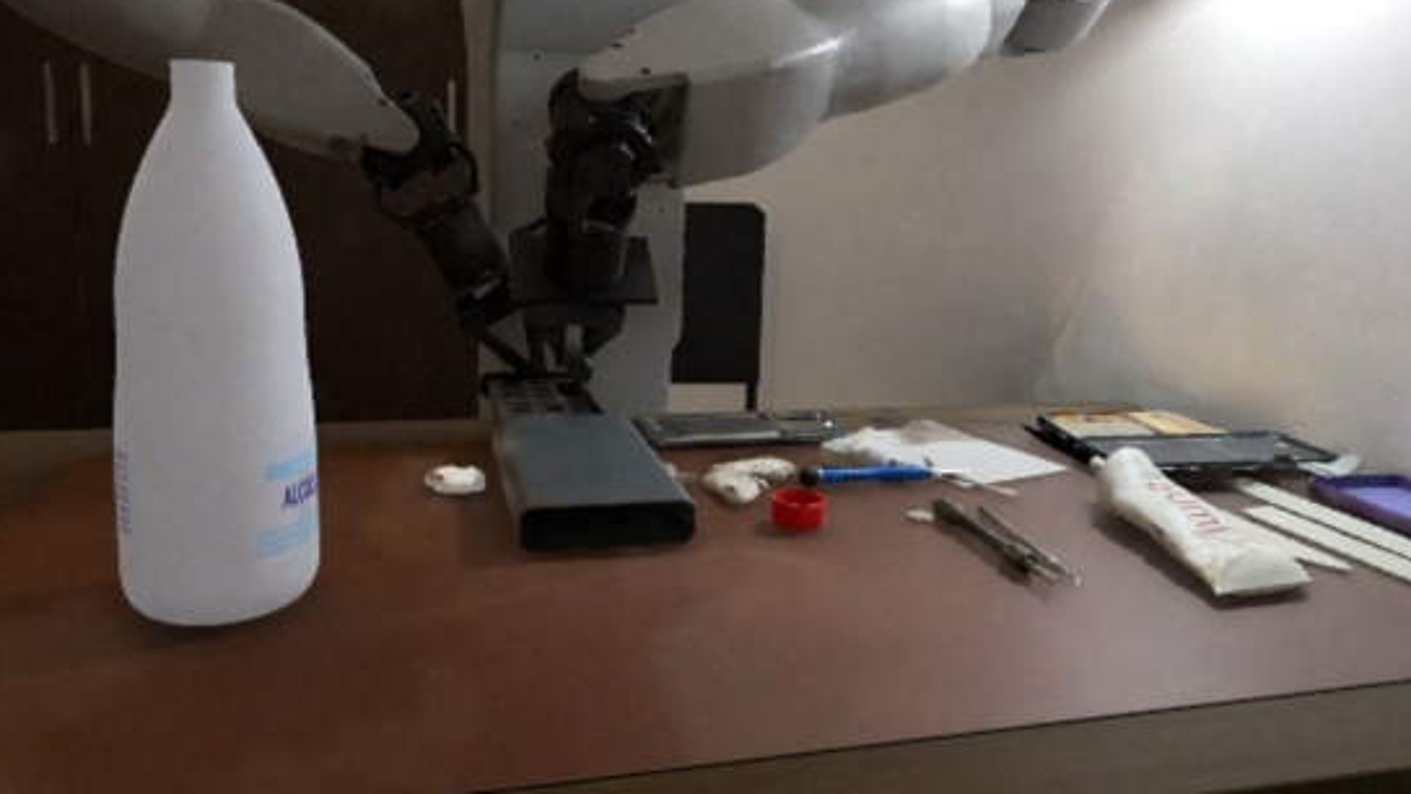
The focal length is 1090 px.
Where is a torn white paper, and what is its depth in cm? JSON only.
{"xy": [942, 455], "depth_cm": 79.0}
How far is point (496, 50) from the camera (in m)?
0.955
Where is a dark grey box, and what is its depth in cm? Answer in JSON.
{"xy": [571, 481], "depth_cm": 61.5}
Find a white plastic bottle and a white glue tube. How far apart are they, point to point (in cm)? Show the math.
White plastic bottle: pixel (203, 374), depth ≈ 45.4 cm
White glue tube: pixel (1217, 541), depth ≈ 57.4 cm
Gap in the image plane ≈ 48.8 cm
Depth gap = 57.4 − 45.4 = 12.0 cm
Straight-line distance = √(gap in the image plane² + depth gap²) = √(48.8² + 12.0²) = 50.3 cm
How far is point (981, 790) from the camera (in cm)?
37.5
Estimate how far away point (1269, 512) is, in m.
0.677
